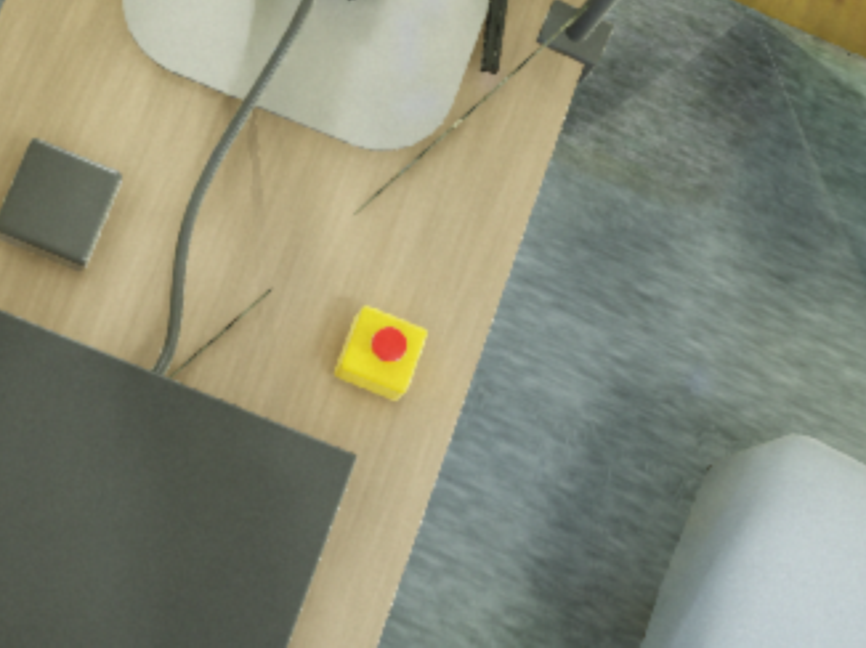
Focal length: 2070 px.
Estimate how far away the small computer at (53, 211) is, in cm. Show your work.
Actual size ≈ 12.5 cm
Edges: (36, 254), (78, 154)
Apparent size = √((78 - 36)² + (254 - 154)²) = 108 px
Depth = focal length × actual size / apparent size = 2070 × 12.5 / 108 = 239.6 cm
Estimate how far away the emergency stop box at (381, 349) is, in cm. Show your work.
Actual size ≈ 8.9 cm
Edges: (366, 388), (395, 316)
Apparent size = √((395 - 366)² + (388 - 316)²) = 78 px
Depth = focal length × actual size / apparent size = 2070 × 8.9 / 78 = 236.2 cm
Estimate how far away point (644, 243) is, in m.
3.254
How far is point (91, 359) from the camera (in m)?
2.279
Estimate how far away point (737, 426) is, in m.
3.186
